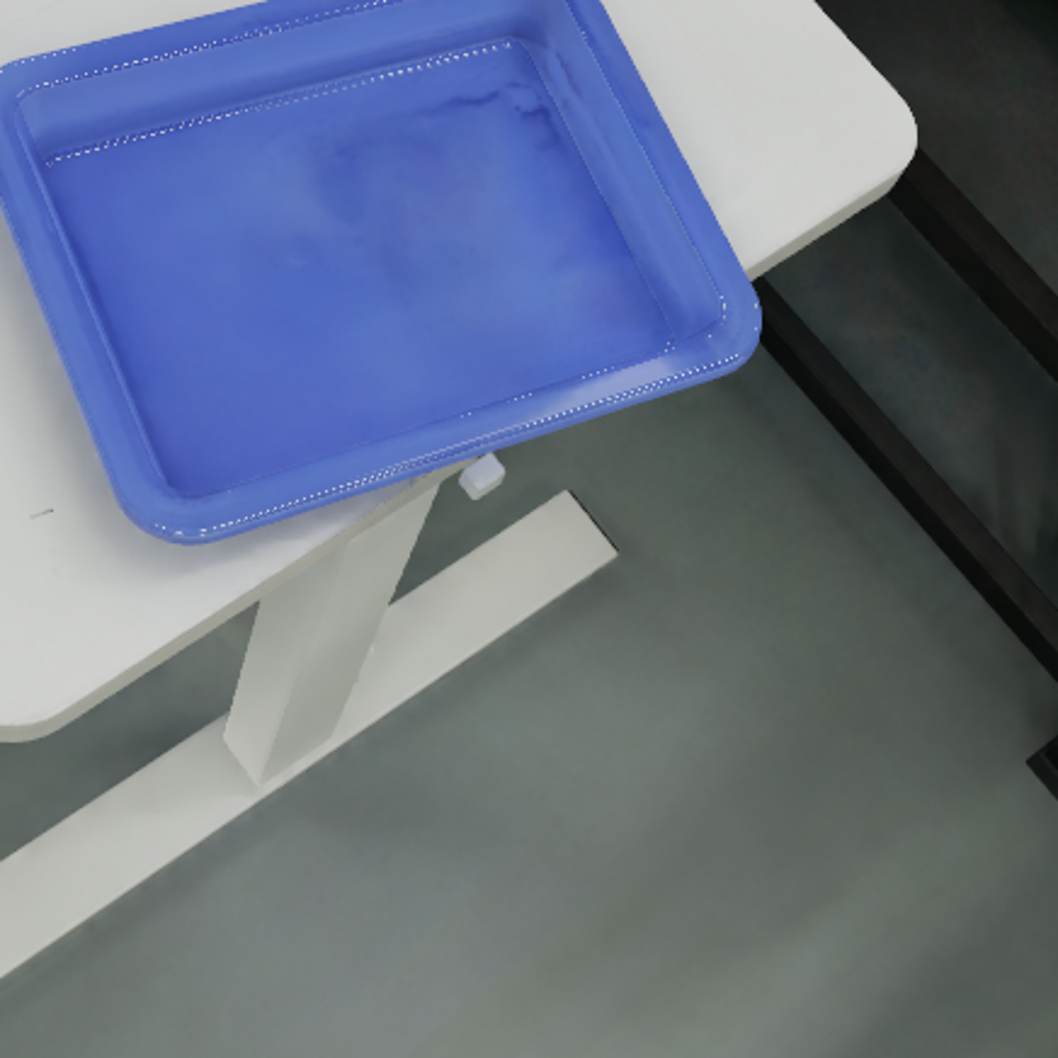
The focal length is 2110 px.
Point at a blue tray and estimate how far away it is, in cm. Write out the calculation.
Pixel: (418, 243)
Edges: (44, 324), (664, 121)
Size in pixels = √((664 − 44)² + (324 − 121)²) = 652 px
Real size ≈ 32.3 cm
Depth = focal length × real size / size in pixels = 2110 × 32.3 / 652 = 104.5 cm
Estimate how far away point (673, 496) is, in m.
1.870
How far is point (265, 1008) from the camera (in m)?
1.609
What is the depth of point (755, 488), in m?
1.890
